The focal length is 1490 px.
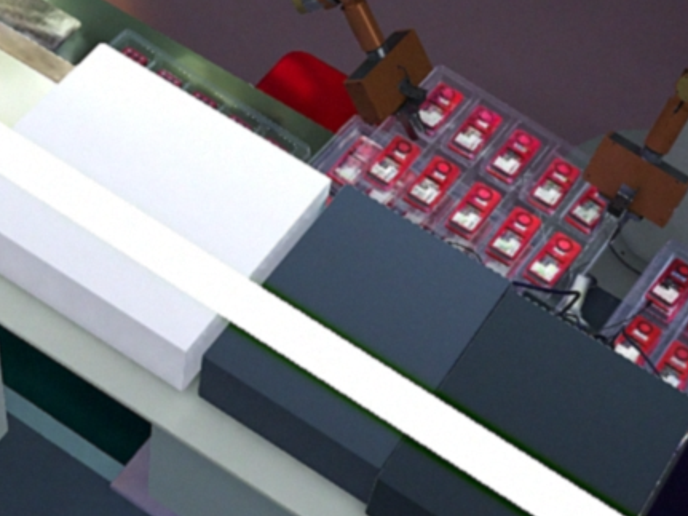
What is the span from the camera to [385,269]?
78.96 inches

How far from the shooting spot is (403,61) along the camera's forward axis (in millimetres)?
2467

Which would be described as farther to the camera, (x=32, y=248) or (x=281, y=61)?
(x=281, y=61)

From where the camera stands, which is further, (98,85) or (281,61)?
(281,61)

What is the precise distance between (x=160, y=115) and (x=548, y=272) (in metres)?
0.703

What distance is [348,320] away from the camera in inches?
76.90

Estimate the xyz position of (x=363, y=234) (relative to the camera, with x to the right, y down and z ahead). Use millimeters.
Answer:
(26, -33, 2032)

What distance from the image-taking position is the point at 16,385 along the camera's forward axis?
2.361 metres

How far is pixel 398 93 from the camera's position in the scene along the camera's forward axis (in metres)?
2.461

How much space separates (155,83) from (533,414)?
72.0 centimetres

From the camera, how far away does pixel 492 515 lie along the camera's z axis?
1.822 metres

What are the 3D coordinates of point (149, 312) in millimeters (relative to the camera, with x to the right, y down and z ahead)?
(-252, 70, 1924)

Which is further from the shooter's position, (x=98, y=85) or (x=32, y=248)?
(x=98, y=85)

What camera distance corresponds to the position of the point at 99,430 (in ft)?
7.670

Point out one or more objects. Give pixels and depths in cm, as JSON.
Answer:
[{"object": "clear tray", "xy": [439, 211], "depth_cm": 243.7}]

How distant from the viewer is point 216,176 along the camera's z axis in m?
2.058

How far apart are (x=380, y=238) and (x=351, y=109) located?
110.3 cm

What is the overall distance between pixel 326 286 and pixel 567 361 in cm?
33.3
